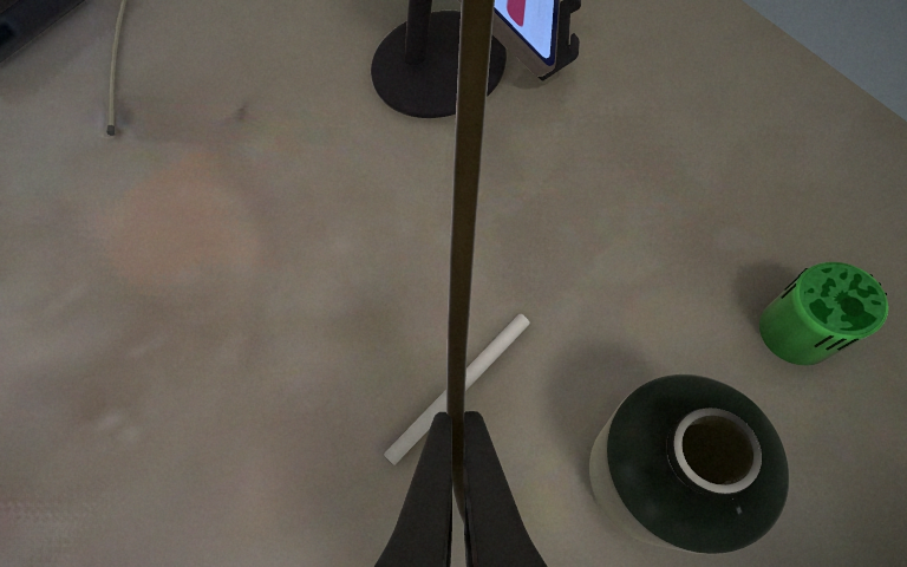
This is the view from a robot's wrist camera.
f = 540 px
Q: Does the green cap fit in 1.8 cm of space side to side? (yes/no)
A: no
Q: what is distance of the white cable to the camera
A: 42 cm
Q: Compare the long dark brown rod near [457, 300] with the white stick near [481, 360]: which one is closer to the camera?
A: the long dark brown rod
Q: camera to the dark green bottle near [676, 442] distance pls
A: 17 cm
